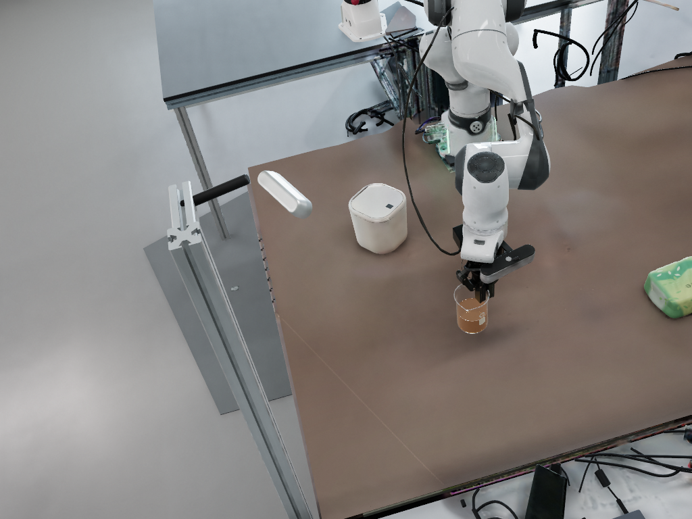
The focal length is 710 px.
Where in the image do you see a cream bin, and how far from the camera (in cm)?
(376, 220), 174.4 cm

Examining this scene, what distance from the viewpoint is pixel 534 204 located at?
1892 millimetres

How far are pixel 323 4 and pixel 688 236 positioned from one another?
70.63 inches

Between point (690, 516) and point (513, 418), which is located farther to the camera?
point (513, 418)

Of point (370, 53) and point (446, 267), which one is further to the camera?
point (370, 53)

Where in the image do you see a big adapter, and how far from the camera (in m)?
(545, 493), 1.276 m

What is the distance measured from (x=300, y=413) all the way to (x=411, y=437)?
248 mm

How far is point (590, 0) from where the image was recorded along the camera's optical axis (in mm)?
2710

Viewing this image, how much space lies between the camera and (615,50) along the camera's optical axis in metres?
2.88

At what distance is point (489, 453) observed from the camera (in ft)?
4.60

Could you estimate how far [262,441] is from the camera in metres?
1.13

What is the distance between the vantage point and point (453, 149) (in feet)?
6.70

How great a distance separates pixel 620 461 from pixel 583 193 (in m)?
0.79

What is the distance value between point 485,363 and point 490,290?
0.16 meters

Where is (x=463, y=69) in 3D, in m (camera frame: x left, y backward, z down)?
(-0.236, -1.412, -0.381)

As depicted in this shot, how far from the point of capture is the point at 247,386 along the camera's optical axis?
3.376ft

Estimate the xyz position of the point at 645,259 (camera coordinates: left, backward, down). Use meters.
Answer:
(-0.723, -1.705, -0.001)

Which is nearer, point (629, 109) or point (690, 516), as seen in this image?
point (690, 516)

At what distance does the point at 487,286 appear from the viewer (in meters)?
1.54
